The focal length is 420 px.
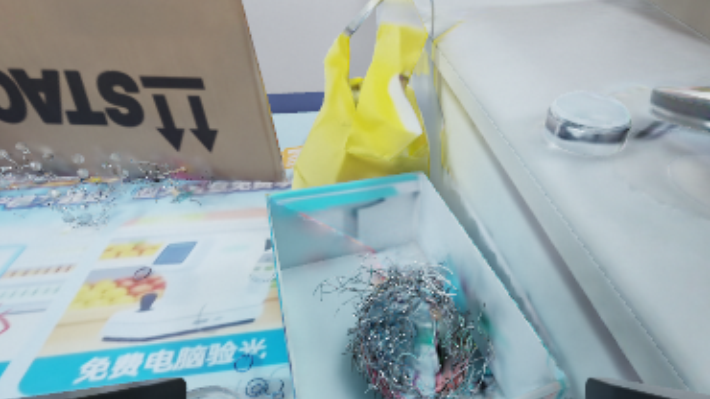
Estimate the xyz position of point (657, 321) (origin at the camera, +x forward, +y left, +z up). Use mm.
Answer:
(166, -134, -54)

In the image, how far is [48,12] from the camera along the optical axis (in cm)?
56.2

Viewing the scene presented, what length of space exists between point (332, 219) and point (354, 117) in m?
0.118

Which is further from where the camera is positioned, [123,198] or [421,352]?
[123,198]

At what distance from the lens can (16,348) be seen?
0.452 meters

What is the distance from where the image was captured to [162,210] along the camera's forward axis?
62.3cm

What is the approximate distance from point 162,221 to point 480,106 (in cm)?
44.4

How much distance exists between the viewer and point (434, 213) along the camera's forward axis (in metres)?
0.449

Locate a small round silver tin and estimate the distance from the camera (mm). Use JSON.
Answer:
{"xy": [591, 117], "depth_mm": 268}

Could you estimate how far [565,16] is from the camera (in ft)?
1.986

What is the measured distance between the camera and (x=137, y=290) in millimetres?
499

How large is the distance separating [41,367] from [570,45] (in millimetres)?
648

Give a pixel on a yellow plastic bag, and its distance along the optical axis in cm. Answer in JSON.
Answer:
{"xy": [375, 140], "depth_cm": 46.6}

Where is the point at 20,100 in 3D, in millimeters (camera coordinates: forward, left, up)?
(643, 433, 131)

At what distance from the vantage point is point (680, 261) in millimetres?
191

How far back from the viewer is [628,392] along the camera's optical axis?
0.066 metres

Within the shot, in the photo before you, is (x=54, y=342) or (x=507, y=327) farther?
(x=54, y=342)

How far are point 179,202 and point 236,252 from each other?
0.153 m

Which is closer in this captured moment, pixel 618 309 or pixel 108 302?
pixel 618 309
